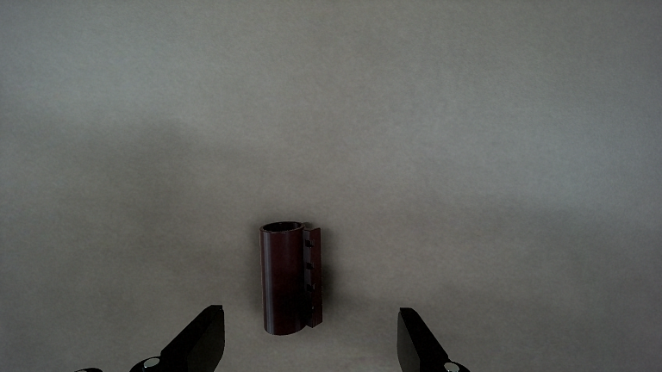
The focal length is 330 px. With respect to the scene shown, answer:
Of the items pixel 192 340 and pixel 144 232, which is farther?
pixel 144 232

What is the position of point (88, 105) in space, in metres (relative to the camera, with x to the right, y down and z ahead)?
(-0.150, -0.050, 0.202)

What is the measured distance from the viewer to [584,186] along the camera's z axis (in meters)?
0.202

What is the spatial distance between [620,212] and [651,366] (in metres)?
0.108

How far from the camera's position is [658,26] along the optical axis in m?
0.191

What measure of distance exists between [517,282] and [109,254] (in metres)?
0.265

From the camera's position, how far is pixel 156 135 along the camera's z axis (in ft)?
0.668

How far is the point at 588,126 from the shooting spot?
0.650ft

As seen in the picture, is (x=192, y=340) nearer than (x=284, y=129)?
Yes

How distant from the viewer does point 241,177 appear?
20.6cm

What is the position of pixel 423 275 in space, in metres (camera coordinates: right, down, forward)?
(0.060, 0.058, 0.211)

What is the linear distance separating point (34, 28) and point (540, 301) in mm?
357

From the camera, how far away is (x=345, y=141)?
0.662 feet

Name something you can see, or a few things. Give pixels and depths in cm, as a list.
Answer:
- dark maroon hollow cylinder (284,290): 18.5 cm

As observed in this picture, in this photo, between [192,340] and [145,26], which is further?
[145,26]

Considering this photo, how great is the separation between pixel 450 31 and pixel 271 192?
145 mm

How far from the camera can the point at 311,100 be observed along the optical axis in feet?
0.654

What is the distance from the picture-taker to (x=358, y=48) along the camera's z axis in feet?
0.641
